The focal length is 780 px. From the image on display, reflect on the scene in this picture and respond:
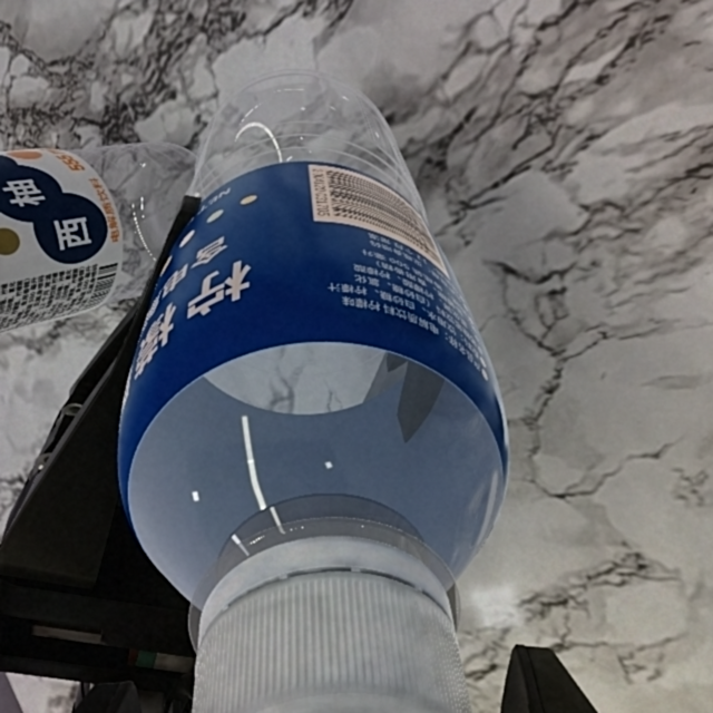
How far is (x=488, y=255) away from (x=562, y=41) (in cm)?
8.2

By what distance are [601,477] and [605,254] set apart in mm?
90

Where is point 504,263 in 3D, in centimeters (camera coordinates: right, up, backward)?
(5.8, 3.7, -30.9)

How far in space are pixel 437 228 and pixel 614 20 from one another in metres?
0.099

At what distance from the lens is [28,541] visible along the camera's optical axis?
15.4 centimetres

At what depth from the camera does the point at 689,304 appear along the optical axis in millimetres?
277

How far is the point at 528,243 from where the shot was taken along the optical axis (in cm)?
30.2

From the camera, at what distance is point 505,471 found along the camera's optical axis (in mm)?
116

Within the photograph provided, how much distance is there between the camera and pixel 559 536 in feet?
1.080

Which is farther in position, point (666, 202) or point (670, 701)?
point (670, 701)

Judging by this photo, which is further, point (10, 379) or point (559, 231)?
point (10, 379)

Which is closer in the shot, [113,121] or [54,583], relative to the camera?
[54,583]

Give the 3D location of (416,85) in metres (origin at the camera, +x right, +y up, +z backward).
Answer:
(0.024, 0.107, -0.308)

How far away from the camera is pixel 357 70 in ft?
1.050

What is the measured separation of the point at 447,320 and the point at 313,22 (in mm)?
251

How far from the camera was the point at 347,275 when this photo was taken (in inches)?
4.38

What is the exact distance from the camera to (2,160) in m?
0.291
